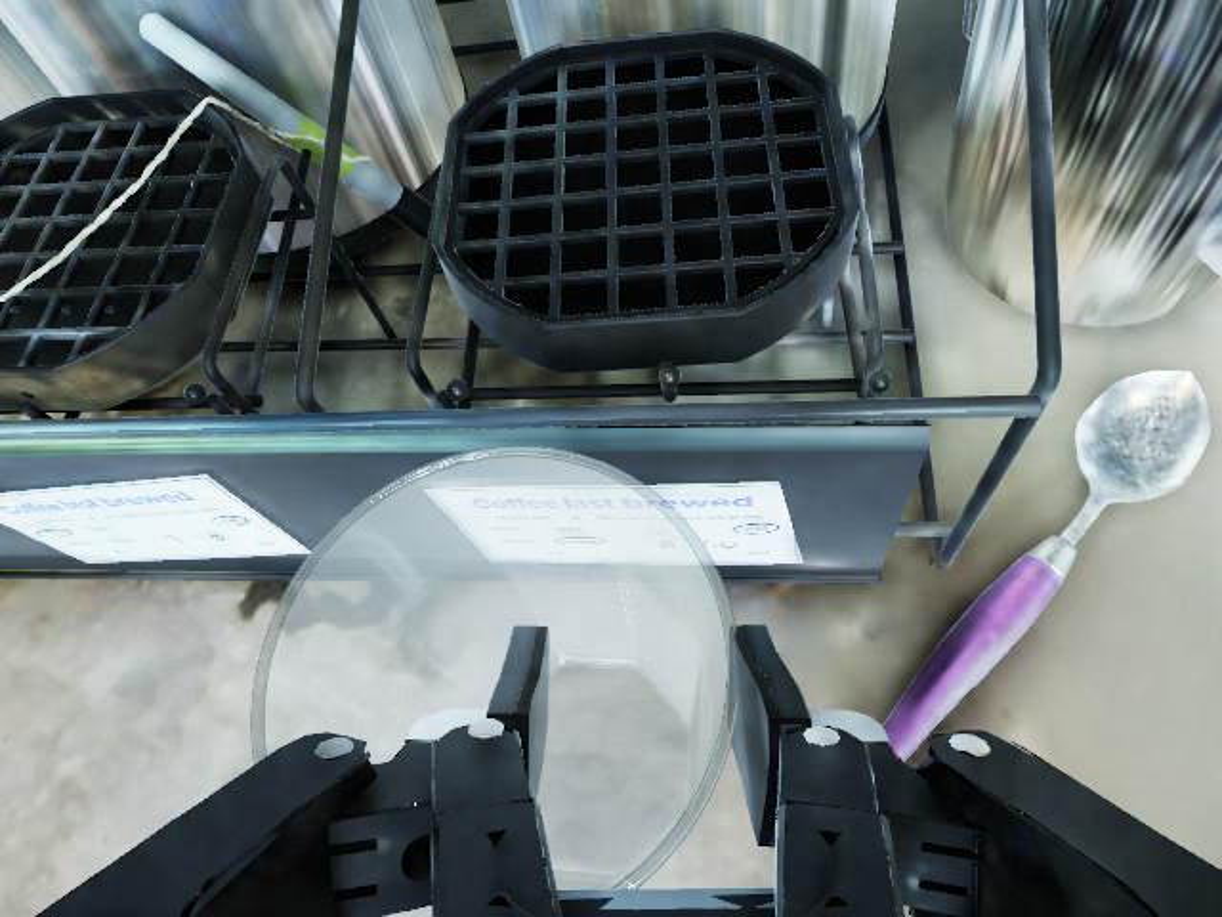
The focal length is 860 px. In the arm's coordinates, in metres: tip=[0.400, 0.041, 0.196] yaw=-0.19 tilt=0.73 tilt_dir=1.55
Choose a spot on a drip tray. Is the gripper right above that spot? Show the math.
Drip tray: at (703, 341)
Where the gripper would land: (680, 758)
Error right in the image ≈ 0.016 m
Error up in the image ≈ 0.080 m
Image right, in the arm's axes = (cos(yaw), sin(yaw)) = (cos(-0.19), sin(-0.19)) = (0.982, -0.189)
Image up, in the arm's axes = (-sin(yaw), cos(yaw)) = (0.189, 0.982)
Move = error right · image right + error up · image up = 0.016 · (0.982, -0.189) + 0.080 · (0.189, 0.982) = (0.031, 0.076) m
New position = tip + move = (0.400, 0.041) + (0.031, 0.076) = (0.431, 0.117) m
Distance to move = √(0.031² + 0.076²) = 0.082 m
Lined up (within 0.02 m)? 0.082 ≥ 0.02, so no
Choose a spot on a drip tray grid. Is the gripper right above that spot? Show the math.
Drip tray grid: at (119, 256)
Where the gripper would land: (680, 758)
Error right in the image ≈ -0.143 m
Error up in the image ≈ 0.121 m
Image right, in the arm's axes = (cos(yaw), sin(yaw)) = (cos(-0.19), sin(-0.19)) = (0.982, -0.189)
Image up, in the arm's axes = (-sin(yaw), cos(yaw)) = (0.189, 0.982)
Move = error right · image right + error up · image up = -0.143 · (0.982, -0.189) + 0.121 · (0.189, 0.982) = (-0.118, 0.146) m
New position = tip + move = (0.400, 0.041) + (-0.118, 0.146) = (0.282, 0.187) m
Distance to move = √((-0.118)² + 0.146²) = 0.188 m
Lined up (within 0.02 m)? 0.188 ≥ 0.02, so no
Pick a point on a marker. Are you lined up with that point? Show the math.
Marker: at (241, 88)
Where the gripper would land: (680, 758)
Error right in the image ≈ -0.123 m
Error up in the image ≈ 0.190 m
Image right, in the arm's axes = (cos(yaw), sin(yaw)) = (cos(-0.19), sin(-0.19)) = (0.982, -0.189)
Image up, in the arm's axes = (-sin(yaw), cos(yaw)) = (0.189, 0.982)
Move = error right · image right + error up · image up = -0.123 · (0.982, -0.189) + 0.190 · (0.189, 0.982) = (-0.085, 0.210) m
New position = tip + move = (0.400, 0.041) + (-0.085, 0.210) = (0.315, 0.251) m
Distance to move = √((-0.085)² + 0.210²) = 0.227 m
Lined up (within 0.02 m)? 0.227 ≥ 0.02, so no
